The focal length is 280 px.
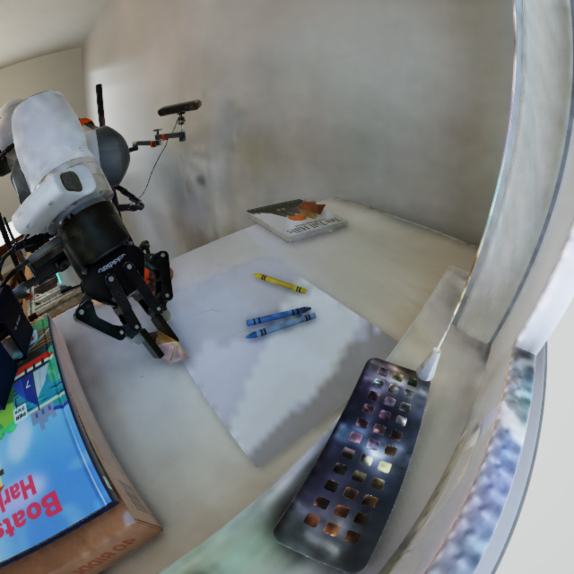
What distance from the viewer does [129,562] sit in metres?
0.115

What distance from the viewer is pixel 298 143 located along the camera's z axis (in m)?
0.772

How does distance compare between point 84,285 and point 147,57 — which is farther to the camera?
point 147,57

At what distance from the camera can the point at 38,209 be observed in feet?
0.529

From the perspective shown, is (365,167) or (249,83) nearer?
(365,167)

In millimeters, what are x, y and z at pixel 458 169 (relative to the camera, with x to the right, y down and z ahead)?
(378, -259, 499)

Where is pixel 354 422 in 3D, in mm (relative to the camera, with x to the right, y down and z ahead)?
(39, 79, 146)

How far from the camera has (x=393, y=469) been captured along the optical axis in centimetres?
12.0

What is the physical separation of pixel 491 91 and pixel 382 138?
29.6 centimetres

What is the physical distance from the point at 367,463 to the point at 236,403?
160 millimetres

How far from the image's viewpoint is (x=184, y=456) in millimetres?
206

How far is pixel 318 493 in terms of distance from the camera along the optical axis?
0.113 meters

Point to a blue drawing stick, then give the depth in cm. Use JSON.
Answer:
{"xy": [253, 322], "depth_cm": 34.1}

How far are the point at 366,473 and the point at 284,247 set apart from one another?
17.12 inches

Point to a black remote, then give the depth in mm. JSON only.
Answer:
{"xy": [370, 465], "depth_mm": 124}

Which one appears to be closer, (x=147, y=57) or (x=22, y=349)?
(x=22, y=349)

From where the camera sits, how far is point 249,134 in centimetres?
88.8

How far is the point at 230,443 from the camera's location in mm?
220

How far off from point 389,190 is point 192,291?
1.745 feet

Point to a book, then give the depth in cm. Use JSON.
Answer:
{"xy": [289, 223], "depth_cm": 57.5}
